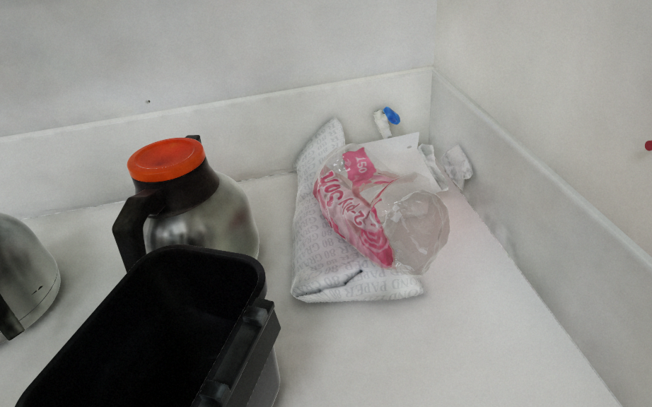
Operator: What's the distance from my viewpoint to the plastic bag near (399, 214)?
A. 46.7 cm
B. 90.6 cm
Robot: A.
Operator: I need the depth offset of the spot at pixel (290, 59) relative to the spot at pixel (345, 193), please.
A. 26.5 cm
B. 8.9 cm
C. 5.2 cm
D. 15.4 cm
Robot: D.
Operator: Find the distance between the plastic bag near (399, 214) and the spot at pixel (345, 193).
A. 2.1 cm
B. 3.5 cm
C. 9.6 cm
D. 5.8 cm
Robot: C.
Operator: Out of the spot at pixel (54, 339) and the spot at pixel (187, 39), which is closer in?
A. the spot at pixel (187, 39)
B. the spot at pixel (54, 339)
Robot: B.
Operator: Could you check which is nearer to the camera, the spot at pixel (450, 79) or the spot at pixel (313, 352)?
A. the spot at pixel (450, 79)
B. the spot at pixel (313, 352)
Robot: B.
Operator: what's the real distance the spot at pixel (305, 168) to the spot at pixel (290, 59)
A. 17.5 cm
B. 8.8 cm
C. 4.5 cm
D. 2.2 cm
Robot: A.
Operator: How far does the camera sit from the spot at pixel (305, 168)?
A. 126.4 cm
B. 41.5 cm
C. 72.4 cm
D. 23.8 cm
Robot: C.
